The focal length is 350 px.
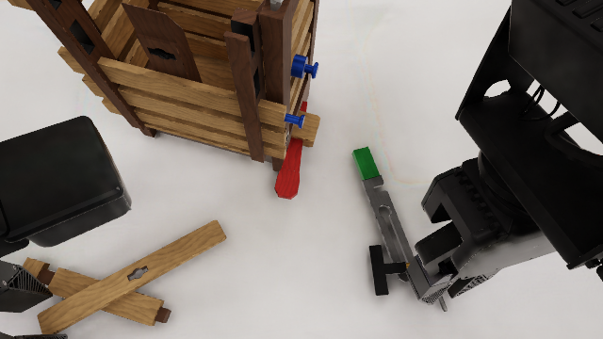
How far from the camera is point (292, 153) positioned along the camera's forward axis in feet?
1.128

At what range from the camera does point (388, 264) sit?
329 millimetres

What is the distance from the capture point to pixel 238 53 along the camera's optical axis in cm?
18.4

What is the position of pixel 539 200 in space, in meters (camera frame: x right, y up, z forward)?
(0.108, -0.014, 0.159)

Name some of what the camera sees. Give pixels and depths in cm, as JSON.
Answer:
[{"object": "long slat", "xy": [105, 292], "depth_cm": 30.7}, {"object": "wedge", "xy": [287, 174], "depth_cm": 33.4}, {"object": "slatted wooden container", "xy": [180, 82], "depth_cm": 24.1}, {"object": "long flat bar", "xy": [367, 160], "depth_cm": 37.2}]

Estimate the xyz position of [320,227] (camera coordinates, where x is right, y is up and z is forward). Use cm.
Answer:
(1.9, -5.8, 35.4)

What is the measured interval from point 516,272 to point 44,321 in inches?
16.96

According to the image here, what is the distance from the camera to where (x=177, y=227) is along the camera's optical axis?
34.7 cm

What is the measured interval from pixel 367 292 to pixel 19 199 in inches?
11.08

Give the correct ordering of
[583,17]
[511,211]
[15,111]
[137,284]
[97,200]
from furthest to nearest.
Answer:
[15,111]
[137,284]
[511,211]
[97,200]
[583,17]

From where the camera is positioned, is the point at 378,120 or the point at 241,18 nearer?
the point at 241,18

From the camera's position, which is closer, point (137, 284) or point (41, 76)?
point (137, 284)

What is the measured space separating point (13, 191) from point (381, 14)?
44.6cm

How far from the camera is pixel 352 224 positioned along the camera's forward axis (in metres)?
0.356

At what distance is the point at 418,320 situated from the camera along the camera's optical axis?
0.325 metres

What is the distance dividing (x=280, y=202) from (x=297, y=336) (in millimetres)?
126

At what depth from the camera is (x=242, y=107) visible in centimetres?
23.7

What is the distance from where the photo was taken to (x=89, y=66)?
242 millimetres
